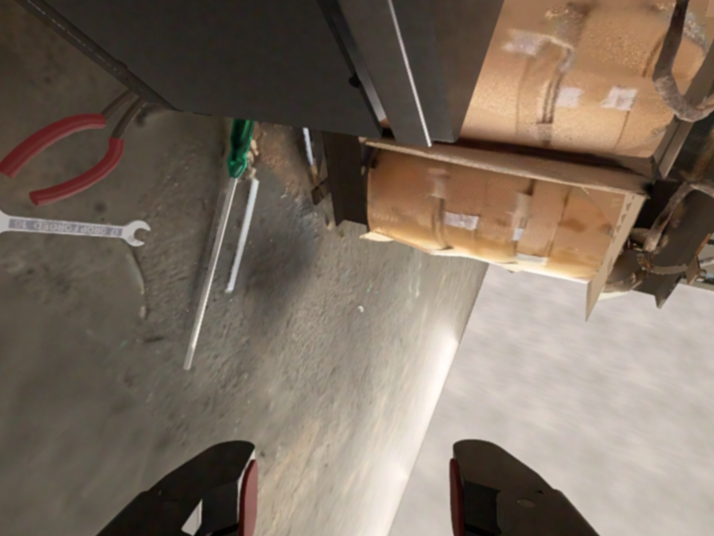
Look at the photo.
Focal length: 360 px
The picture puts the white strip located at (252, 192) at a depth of 25.3 in.
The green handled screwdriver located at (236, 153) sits 22.1 in from the camera.
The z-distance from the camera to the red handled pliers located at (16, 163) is 13.5 in.
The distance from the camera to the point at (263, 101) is 6.2 in.
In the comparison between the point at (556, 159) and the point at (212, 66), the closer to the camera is the point at (212, 66).
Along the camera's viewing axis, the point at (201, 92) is 6.7 in out.
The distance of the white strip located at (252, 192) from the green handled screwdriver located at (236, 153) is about 3.6 in.
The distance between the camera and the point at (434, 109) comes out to 5.0 in.
